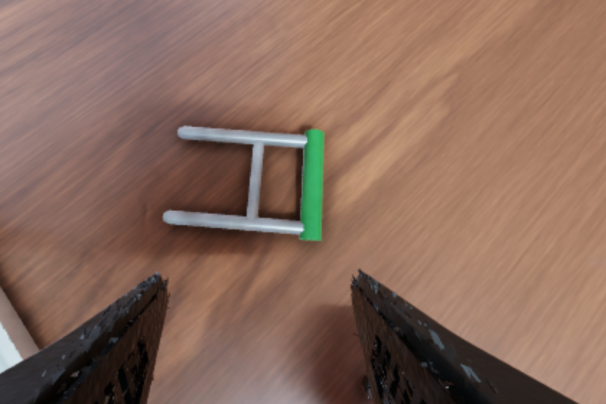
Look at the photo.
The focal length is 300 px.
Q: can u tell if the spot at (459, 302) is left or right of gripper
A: right
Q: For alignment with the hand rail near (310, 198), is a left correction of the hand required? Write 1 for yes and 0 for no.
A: 0
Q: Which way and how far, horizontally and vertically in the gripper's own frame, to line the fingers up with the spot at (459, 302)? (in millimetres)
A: right: 105; down: 55
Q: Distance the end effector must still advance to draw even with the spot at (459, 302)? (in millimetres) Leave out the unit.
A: 48
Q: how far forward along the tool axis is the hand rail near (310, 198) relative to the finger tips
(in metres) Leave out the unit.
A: 0.071
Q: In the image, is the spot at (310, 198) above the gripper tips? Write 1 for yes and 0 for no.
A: 1
